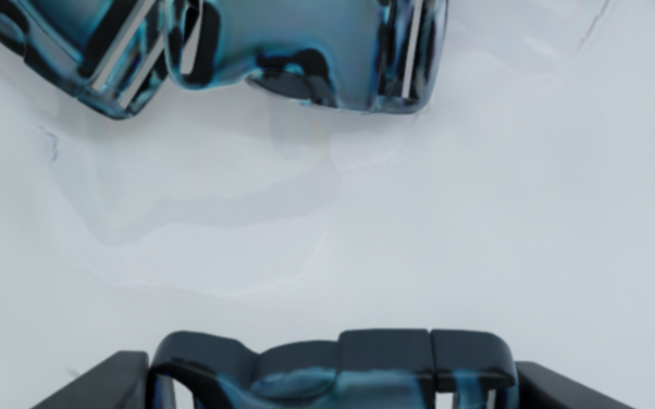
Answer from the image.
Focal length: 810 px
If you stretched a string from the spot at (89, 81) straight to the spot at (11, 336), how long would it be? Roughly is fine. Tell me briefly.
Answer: ~5 cm
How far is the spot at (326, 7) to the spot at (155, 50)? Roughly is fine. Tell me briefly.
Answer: About 3 cm.
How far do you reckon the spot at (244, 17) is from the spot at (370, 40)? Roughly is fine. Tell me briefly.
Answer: approx 2 cm
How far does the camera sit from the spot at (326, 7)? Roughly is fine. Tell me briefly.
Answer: About 13 cm from the camera.
